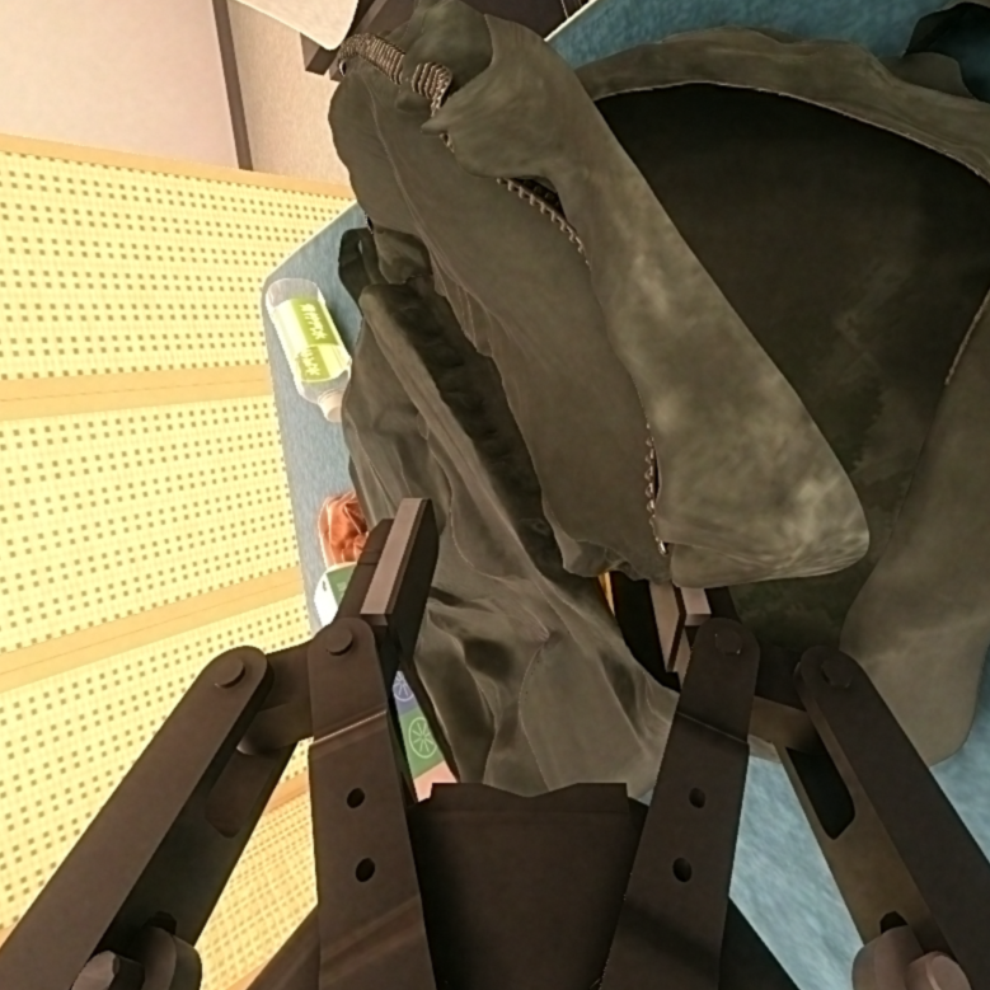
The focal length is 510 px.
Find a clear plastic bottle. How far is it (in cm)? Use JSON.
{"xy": [313, 341], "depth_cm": 50.9}
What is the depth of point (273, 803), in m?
1.15
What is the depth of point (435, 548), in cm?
14.3
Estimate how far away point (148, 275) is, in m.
1.02
